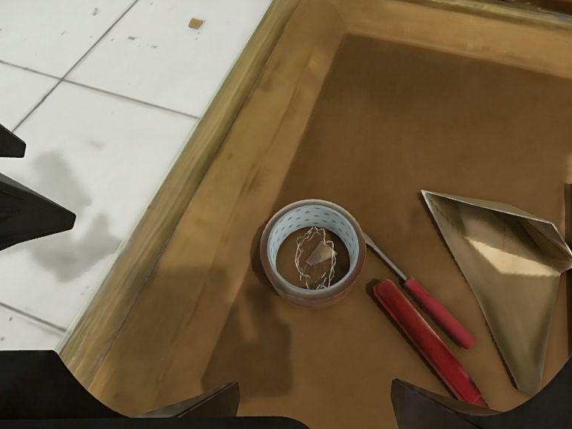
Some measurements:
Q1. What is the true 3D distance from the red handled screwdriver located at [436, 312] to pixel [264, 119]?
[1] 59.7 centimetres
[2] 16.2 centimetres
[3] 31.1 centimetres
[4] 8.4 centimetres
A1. [3]

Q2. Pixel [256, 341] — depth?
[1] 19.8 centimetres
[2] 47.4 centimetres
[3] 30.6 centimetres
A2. [3]

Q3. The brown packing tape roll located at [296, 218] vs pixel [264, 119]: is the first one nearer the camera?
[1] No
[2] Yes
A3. [2]

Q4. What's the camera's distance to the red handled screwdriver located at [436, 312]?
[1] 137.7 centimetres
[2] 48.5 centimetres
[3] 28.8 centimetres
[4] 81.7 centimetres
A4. [3]

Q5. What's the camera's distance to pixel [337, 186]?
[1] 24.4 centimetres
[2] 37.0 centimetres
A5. [2]

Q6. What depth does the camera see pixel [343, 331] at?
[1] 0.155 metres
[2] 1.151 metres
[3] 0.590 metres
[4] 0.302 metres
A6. [4]

